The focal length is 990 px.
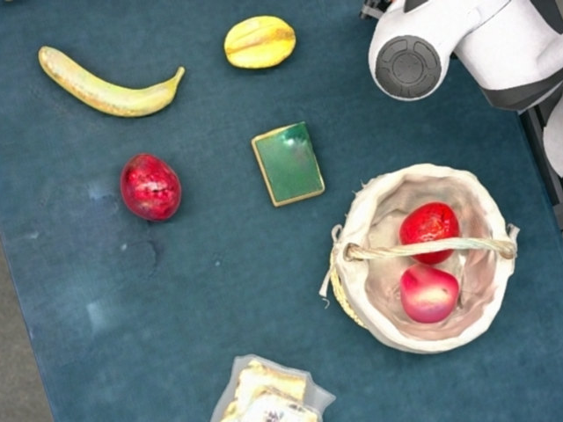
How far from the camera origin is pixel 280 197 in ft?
4.224

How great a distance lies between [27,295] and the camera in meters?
1.259

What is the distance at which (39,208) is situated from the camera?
1.279m

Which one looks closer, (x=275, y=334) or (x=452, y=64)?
(x=275, y=334)

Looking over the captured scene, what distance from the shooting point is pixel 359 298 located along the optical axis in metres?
1.191

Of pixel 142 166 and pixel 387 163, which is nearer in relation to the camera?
pixel 142 166

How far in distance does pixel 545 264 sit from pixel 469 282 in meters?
0.150

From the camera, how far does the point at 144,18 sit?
133.6 centimetres

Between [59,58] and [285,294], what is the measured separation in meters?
0.424

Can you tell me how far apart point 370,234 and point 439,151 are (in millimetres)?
160

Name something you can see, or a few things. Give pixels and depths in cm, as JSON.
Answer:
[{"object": "pinkish-red fruit", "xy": [427, 294], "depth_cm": 122.2}, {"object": "yellow banana", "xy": [107, 92], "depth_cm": 127.6}, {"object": "yellow star fruit", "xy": [250, 40], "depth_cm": 127.9}, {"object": "dark red fruit", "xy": [158, 185], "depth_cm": 122.4}]

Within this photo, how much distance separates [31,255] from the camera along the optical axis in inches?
49.91

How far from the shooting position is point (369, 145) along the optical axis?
4.406 feet

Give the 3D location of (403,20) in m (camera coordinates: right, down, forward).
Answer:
(0.128, -0.200, 1.036)

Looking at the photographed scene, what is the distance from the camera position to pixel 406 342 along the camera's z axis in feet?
3.884

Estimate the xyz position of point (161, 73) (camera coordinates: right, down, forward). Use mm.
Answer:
(-161, -184, 1326)

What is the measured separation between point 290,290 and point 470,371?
0.262 metres

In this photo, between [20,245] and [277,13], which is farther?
[277,13]
